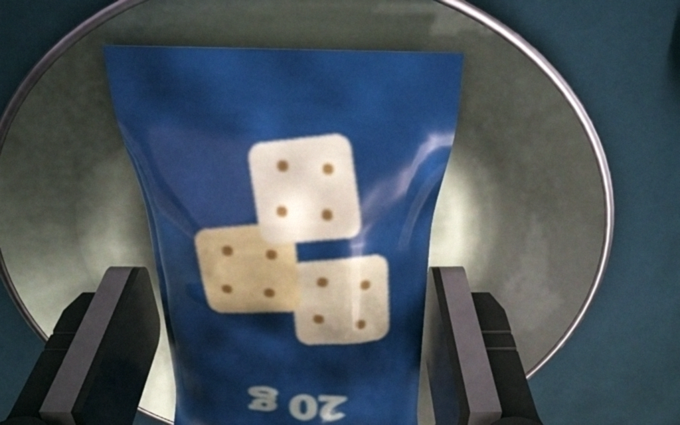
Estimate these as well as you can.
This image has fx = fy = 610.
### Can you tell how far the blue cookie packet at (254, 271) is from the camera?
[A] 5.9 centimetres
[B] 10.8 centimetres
B

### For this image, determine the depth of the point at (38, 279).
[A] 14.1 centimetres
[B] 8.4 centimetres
A

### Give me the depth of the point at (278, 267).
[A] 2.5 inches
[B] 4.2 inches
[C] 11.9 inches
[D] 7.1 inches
B

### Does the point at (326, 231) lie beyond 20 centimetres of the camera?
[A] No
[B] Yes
A

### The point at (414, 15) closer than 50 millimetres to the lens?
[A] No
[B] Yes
A

